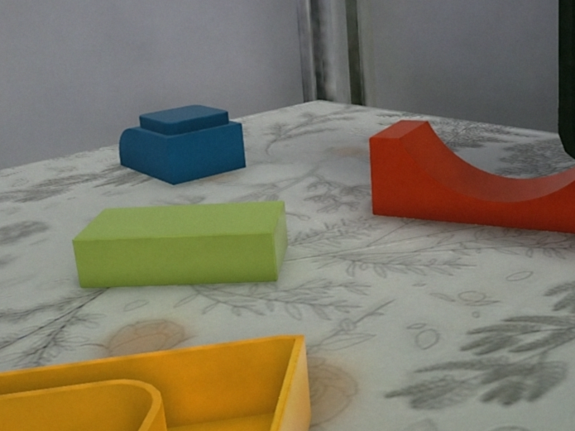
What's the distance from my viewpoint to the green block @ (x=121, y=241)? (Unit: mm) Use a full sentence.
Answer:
From the viewpoint of this photo, the green block @ (x=121, y=241) is 200 mm away.
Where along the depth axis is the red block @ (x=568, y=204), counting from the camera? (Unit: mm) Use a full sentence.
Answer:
The z-distance from the camera to the red block @ (x=568, y=204) is 212 mm.
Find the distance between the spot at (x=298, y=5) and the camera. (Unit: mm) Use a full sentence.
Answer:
Seen from the camera, the spot at (x=298, y=5) lies at a depth of 436 mm.
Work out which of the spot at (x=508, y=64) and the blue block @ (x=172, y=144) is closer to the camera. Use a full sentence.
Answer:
Of the blue block @ (x=172, y=144) and the spot at (x=508, y=64), the one nearer the lens is the blue block @ (x=172, y=144).
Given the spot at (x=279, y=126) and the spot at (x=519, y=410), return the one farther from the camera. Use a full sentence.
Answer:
Of the spot at (x=279, y=126) and the spot at (x=519, y=410), the one farther from the camera is the spot at (x=279, y=126).
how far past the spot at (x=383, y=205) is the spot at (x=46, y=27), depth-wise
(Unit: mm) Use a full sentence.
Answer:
In this image, the spot at (x=46, y=27) is behind the spot at (x=383, y=205) by roughly 119 mm.
